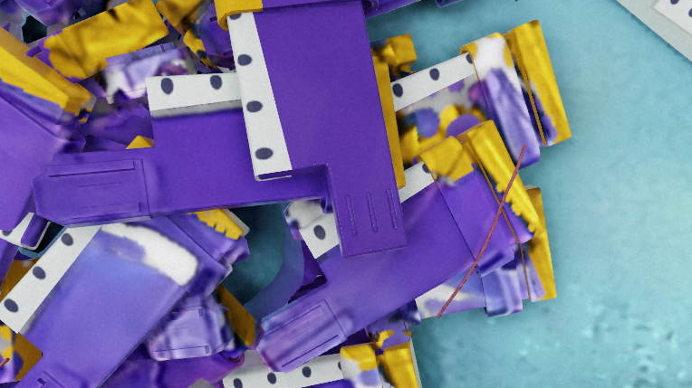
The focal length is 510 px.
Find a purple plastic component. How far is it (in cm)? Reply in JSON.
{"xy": [331, 123], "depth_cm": 12.3}
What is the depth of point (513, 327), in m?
0.17
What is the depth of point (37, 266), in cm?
13.1
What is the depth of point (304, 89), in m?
0.12
